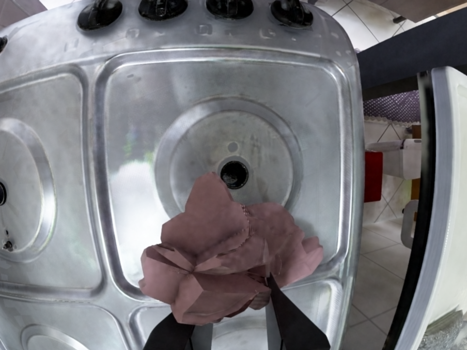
(1) Robot, how far forward along the approach axis is the stove knob at 290,10 from your fingertips (m)? Reply in plain English.
Solution: Still 0.065 m.
(2) The steel gas stove at 72,171: left or right of the hand? Reply in plain English.
Solution: My answer: left.
(3) To line the hand up with the stove knob at 290,10, how far left or right, and how far up or down (m)? Reply in plain English.
Solution: 0.045 m to the right and 0.224 m up.
(4) gripper pushed 0.01 m where it points... still short of the steel gas stove at 72,171? Return a boolean.
Solution: True
